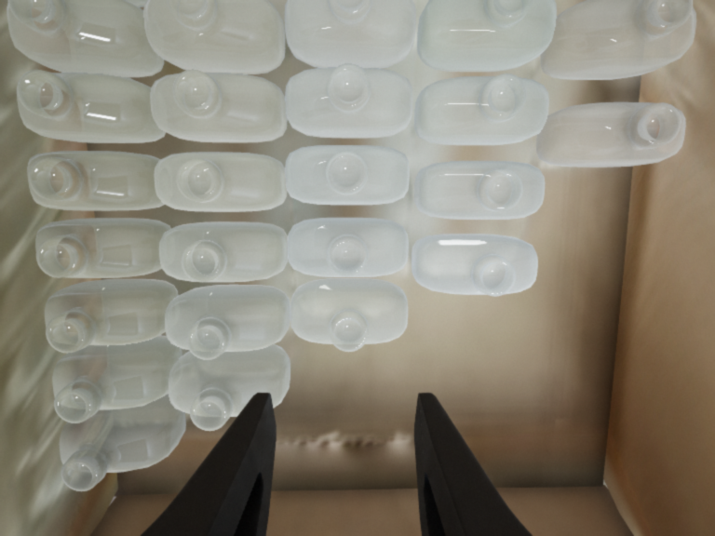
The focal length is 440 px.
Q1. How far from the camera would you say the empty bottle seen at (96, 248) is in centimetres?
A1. roughly 13.0 cm

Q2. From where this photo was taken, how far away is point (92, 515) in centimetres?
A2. roughly 16.4 cm

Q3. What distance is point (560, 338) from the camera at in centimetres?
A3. roughly 17.4 cm

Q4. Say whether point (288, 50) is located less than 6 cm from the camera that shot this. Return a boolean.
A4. false

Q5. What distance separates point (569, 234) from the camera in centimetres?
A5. roughly 16.7 cm

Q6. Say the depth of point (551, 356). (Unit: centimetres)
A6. roughly 17.5 cm

